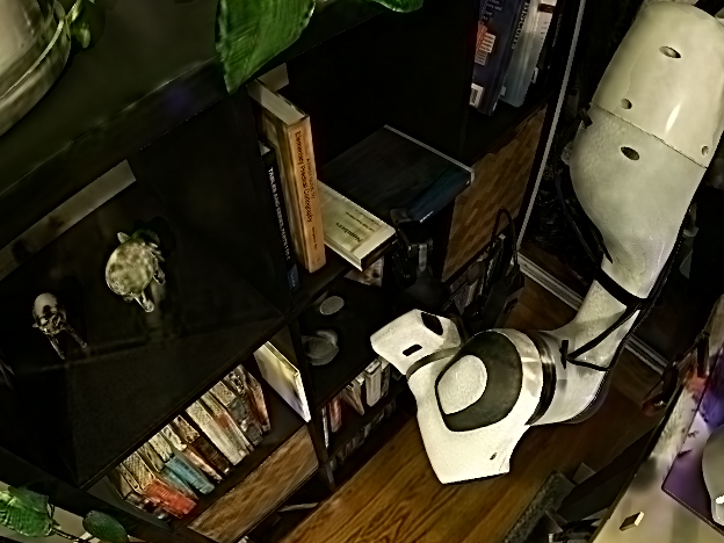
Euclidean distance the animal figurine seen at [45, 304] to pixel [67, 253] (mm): 183
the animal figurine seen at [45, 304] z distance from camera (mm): 560
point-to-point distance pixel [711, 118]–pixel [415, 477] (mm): 1468
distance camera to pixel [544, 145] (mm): 1087
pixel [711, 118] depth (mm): 310
